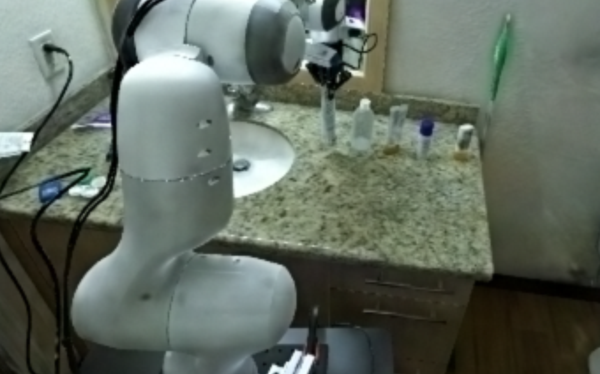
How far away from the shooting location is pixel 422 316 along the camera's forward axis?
111.1 centimetres

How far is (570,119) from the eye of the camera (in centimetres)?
115.0

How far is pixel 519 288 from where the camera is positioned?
69.23 inches

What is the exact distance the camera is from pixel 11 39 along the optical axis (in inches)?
45.32

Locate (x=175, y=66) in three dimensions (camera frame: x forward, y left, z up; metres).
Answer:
(0.436, 0.112, 0.124)

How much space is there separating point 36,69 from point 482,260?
3.988ft

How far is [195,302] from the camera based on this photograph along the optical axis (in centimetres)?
54.2

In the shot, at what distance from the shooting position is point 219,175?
0.483 metres

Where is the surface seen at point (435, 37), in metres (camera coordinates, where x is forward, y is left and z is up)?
(1.108, -0.401, 0.435)

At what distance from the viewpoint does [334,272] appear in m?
1.071

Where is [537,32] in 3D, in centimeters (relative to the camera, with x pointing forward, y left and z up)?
(100.2, -67.0, 43.0)

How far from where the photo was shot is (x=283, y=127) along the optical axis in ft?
4.299

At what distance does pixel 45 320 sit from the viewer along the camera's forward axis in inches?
59.71
